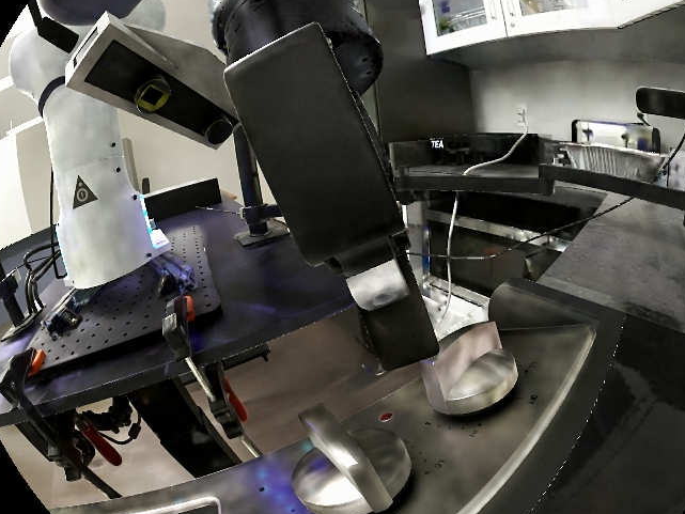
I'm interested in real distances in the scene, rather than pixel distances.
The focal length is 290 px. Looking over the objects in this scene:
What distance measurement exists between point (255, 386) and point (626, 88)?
6.936ft

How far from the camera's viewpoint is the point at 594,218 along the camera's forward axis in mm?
300

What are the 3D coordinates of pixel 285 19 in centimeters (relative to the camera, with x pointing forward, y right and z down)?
(8.5, -2.5, -9.3)

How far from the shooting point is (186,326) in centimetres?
22.3

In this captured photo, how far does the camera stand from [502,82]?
101.1cm

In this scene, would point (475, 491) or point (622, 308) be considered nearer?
point (475, 491)

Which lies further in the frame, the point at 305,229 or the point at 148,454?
the point at 148,454

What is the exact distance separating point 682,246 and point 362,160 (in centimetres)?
42.7

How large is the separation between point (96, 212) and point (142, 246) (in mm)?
78

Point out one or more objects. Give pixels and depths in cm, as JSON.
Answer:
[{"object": "stove knob", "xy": [363, 487], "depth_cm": 7.3}]

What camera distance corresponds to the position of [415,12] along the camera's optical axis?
865 mm

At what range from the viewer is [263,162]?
64 millimetres

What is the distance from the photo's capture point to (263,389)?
128.7 cm

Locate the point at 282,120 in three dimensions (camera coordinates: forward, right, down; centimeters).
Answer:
(6.0, -1.4, -3.1)

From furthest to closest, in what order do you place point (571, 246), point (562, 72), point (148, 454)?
1. point (148, 454)
2. point (562, 72)
3. point (571, 246)

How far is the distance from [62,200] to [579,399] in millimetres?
491

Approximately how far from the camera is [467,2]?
0.651 m

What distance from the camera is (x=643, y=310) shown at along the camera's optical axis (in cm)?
12.2
